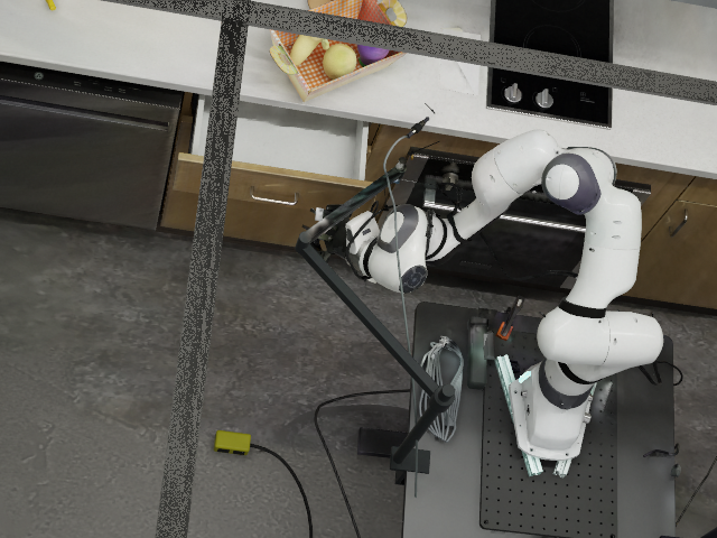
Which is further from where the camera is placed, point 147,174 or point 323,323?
point 323,323

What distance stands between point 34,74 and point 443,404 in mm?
1216

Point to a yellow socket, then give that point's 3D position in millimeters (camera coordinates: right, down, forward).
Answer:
(230,443), at (-328, 446, 4082)

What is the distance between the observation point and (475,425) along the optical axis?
3478 millimetres

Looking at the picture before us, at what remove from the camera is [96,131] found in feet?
12.155

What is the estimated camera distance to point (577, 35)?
3.778 meters

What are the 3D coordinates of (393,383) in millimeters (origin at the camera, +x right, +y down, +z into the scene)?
(95, 308, 4282)

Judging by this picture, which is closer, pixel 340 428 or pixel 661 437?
pixel 661 437

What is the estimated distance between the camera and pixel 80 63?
3.497 meters

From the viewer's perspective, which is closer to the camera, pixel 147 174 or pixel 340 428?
pixel 147 174

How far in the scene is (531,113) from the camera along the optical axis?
3.663m

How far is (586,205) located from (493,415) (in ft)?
2.005

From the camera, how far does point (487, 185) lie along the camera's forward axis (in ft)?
10.487

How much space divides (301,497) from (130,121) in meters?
1.095

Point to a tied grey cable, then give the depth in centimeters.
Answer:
(450,420), 346.1 centimeters

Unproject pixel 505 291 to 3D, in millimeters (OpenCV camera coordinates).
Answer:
(412, 64, 4460)

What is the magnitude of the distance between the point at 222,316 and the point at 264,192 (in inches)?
29.17

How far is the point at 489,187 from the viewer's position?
10.489 feet

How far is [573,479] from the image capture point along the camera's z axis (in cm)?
345.8
